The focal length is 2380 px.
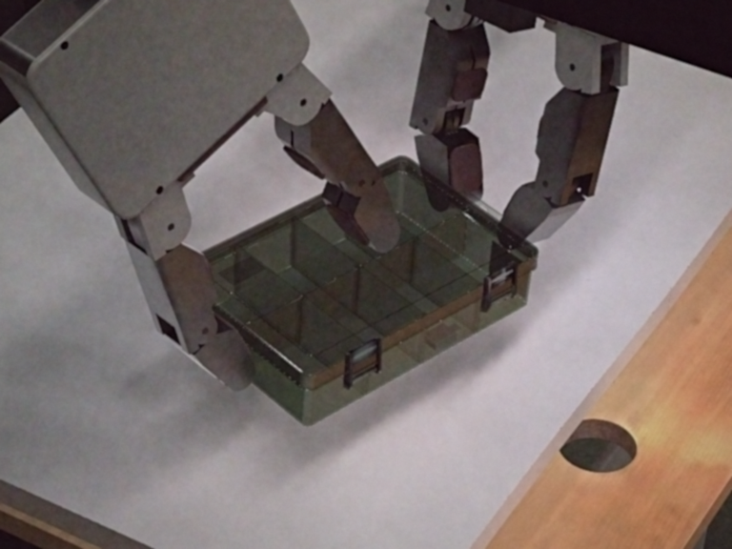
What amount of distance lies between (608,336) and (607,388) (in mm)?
35

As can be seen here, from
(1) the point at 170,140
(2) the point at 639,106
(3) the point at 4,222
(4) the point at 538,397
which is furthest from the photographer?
(2) the point at 639,106

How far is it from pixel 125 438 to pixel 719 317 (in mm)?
427

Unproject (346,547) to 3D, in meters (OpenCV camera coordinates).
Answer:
(-0.012, 0.163, 1.417)

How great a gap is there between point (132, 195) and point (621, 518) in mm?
381

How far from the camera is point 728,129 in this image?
1.775 metres

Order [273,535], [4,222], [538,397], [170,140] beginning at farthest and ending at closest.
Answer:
[4,222]
[538,397]
[273,535]
[170,140]

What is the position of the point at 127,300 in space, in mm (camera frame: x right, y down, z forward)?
(-160, 18, 1590)

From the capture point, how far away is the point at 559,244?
1.657 metres

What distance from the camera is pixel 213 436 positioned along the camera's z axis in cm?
148.9

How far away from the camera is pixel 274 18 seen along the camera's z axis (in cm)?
133.6

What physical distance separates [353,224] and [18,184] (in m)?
0.335

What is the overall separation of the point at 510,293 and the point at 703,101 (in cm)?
36.9

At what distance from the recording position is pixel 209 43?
1.314m

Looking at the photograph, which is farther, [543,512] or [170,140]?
[543,512]

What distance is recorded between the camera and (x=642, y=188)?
1713 millimetres

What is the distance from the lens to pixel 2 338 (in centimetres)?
155.4

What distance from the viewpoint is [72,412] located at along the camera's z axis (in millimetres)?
1501

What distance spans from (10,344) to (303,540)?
0.853 ft

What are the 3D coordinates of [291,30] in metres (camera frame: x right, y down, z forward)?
(-0.042, -0.139, 1.348)

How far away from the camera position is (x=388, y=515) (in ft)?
4.724

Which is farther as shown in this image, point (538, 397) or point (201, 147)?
point (538, 397)
